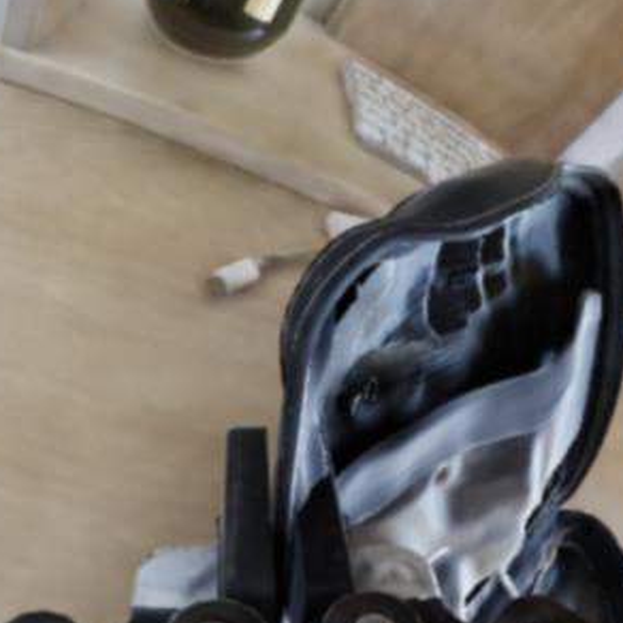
[request] Could you estimate how far the surface at (161, 353) is from the camera (centimetres)?
[reply] 16.8 cm
[request] Depth estimate for the keyboard at pixel (446, 154), please. [centimetres]
[reply] 35.1 cm
[request] The white adapter at pixel (242, 267) nearer to the lens than the surface at (327, 225)? Answer yes or no.
[reply] yes
[request] What's the camera depth reading for the surface at (272, 176) (centimetres)?
[reply] 25.1 cm
[request] The surface at (532, 282) farther than the surface at (483, 517) by (centimetres)?
[reply] 5.9 cm
